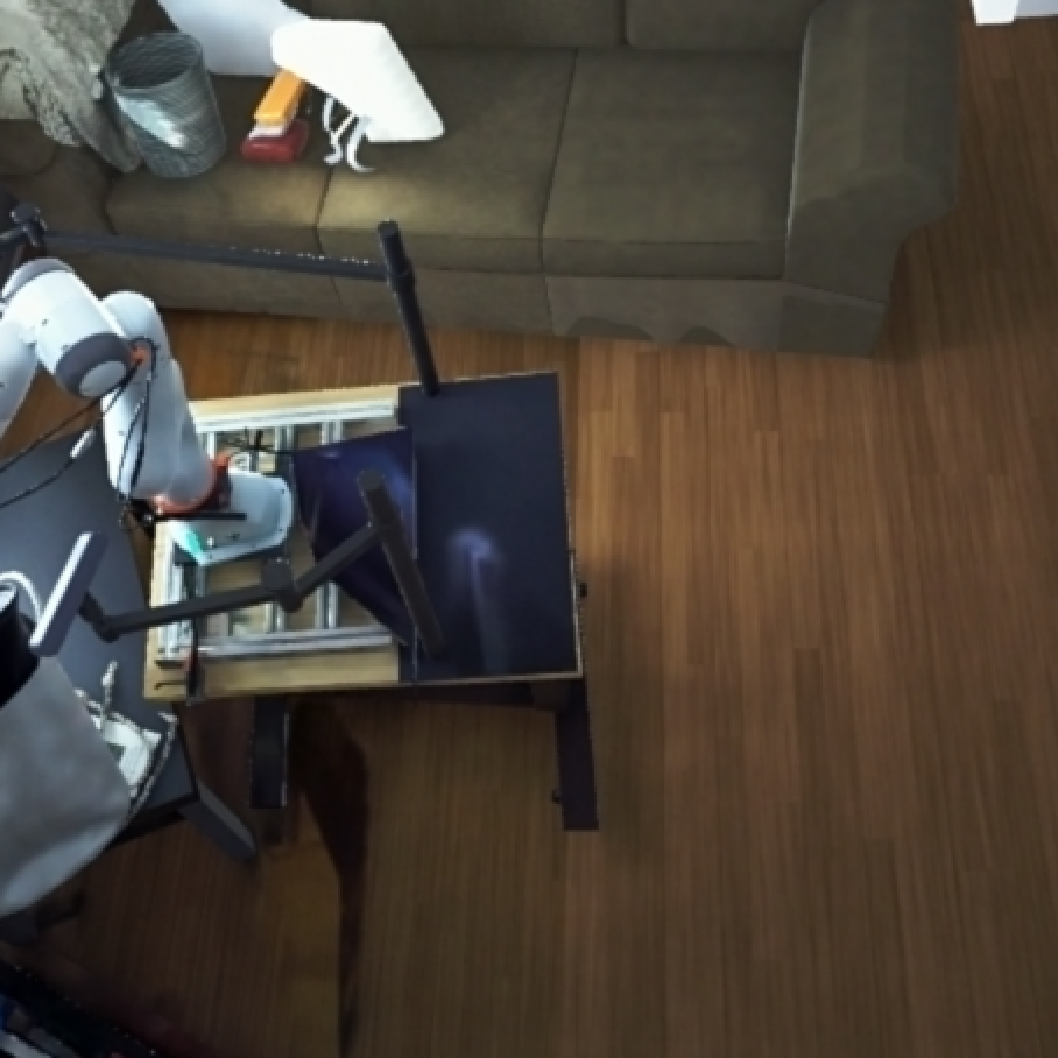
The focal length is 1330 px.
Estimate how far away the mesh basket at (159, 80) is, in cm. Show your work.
Real size ≈ 34.5 cm
Edge pixels: (141, 37), (205, 170)
Apparent size = sqrt((205 - 141)^2 + (170 - 37)^2) = 148 px
Depth = focal length * real size / apparent size = 1330 * 34.5 / 148 = 310.0 cm
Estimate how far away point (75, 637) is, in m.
2.704
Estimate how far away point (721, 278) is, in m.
3.056
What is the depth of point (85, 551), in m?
1.742
